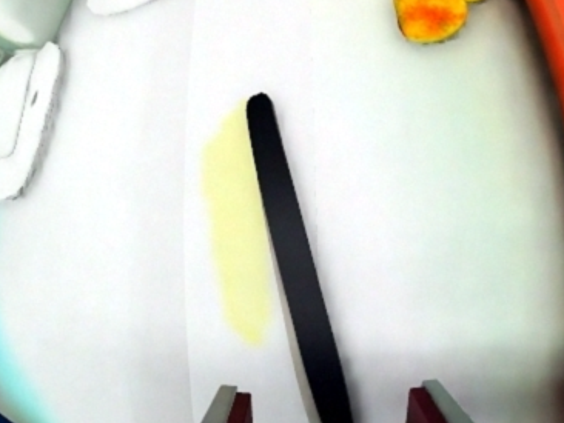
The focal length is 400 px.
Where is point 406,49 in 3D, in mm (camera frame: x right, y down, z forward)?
(48, -61, 139)

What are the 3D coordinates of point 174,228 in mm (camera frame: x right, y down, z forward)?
(-46, 8, 170)

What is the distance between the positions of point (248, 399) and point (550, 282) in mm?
102

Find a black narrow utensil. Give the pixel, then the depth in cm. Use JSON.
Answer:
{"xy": [287, 222], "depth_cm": 14.5}

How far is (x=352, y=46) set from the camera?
0.147 metres

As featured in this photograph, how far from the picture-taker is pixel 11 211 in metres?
0.226

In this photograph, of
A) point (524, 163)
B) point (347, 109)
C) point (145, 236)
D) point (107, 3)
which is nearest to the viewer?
point (524, 163)

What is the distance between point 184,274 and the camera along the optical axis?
0.165m

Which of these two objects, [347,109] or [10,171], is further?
[10,171]

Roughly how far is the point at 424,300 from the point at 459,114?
0.217ft

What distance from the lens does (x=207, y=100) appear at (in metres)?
0.171

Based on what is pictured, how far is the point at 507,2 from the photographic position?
12.4 centimetres

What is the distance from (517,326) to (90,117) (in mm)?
225

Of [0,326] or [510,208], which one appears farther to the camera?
[0,326]

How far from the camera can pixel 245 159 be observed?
15.9cm

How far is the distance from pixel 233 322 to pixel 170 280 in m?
0.035

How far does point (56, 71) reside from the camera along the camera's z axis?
21.3 centimetres

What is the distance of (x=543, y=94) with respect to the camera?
11.7 cm
